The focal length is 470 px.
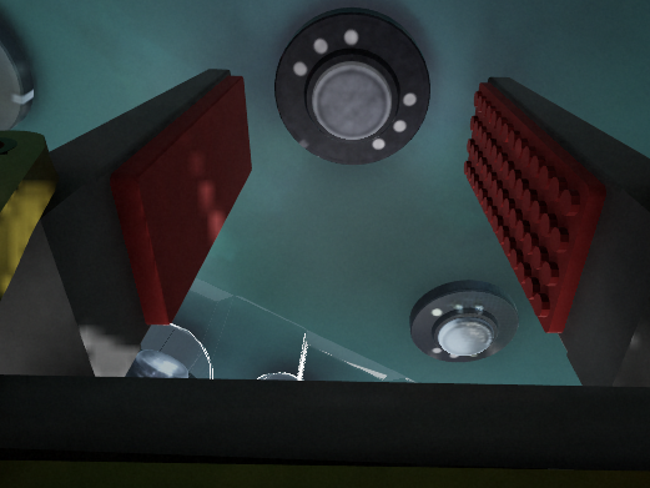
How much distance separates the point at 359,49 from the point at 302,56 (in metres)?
0.013

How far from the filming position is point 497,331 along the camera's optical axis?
15.2 cm

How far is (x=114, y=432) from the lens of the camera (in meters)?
0.024

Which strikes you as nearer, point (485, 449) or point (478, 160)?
point (485, 449)

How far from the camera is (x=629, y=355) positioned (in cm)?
4.6

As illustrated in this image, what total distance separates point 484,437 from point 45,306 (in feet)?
0.135

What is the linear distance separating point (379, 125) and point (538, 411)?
0.092m

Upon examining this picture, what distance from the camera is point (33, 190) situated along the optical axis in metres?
0.040

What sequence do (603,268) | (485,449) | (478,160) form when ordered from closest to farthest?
(485,449) < (603,268) < (478,160)

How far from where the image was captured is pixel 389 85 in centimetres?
10.5

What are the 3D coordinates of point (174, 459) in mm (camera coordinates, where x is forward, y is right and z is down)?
(24, -7, 10)

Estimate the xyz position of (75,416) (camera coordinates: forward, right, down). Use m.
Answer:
(0.025, -0.012, 0.009)

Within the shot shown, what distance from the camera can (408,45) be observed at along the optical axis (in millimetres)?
102

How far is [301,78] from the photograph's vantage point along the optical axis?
0.107 m

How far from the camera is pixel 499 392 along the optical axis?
25mm

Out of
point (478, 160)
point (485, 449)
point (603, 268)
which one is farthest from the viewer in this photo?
point (478, 160)

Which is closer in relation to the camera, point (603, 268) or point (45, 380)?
point (45, 380)

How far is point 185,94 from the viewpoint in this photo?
0.082 m

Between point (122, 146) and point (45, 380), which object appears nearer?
point (45, 380)

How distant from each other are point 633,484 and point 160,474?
21mm

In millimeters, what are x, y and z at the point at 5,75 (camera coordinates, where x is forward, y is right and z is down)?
(113, -72, -38)

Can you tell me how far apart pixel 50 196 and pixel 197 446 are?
0.032 meters
